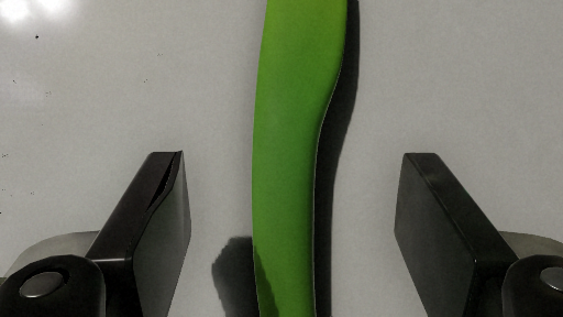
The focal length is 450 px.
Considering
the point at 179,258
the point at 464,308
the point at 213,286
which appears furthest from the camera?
the point at 213,286

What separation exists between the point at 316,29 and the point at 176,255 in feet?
0.225

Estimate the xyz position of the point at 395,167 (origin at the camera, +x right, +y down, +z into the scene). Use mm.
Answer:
(31, 3, 121)

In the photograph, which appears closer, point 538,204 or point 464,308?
point 464,308

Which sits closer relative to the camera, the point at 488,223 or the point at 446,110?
the point at 488,223

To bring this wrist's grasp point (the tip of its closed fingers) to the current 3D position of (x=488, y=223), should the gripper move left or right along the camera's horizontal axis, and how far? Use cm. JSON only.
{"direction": "right", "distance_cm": 2.9}

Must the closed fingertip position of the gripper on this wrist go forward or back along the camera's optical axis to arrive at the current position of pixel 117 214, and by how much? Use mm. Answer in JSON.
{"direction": "back", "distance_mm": 30}

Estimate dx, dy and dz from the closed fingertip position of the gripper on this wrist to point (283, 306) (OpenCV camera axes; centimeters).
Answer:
(-0.2, 2.8, 0.1)

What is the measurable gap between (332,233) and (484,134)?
51 millimetres

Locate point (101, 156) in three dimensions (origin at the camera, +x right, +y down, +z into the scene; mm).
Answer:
(-49, 0, 120)

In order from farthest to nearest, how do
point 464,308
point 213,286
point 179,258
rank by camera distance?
point 213,286 → point 179,258 → point 464,308

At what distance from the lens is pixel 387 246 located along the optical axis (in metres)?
0.117

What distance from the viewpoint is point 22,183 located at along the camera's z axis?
0.389 ft

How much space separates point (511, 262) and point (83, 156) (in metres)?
0.105

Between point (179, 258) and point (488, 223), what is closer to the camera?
point (488, 223)

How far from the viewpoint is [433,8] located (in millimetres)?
131

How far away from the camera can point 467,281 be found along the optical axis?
0.207 ft

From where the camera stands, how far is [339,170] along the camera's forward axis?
12.1cm

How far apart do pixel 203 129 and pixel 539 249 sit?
8.5cm

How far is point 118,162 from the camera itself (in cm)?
12.0

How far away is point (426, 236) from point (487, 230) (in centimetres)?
1.6

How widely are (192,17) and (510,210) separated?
0.339 feet

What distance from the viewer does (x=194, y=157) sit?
121 mm

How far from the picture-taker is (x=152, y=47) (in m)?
0.127

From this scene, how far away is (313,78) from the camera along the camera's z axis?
11.4cm

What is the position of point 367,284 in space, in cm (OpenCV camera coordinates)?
(2.2, 3.3, 11.5)

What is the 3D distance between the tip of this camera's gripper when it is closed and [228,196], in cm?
2.5
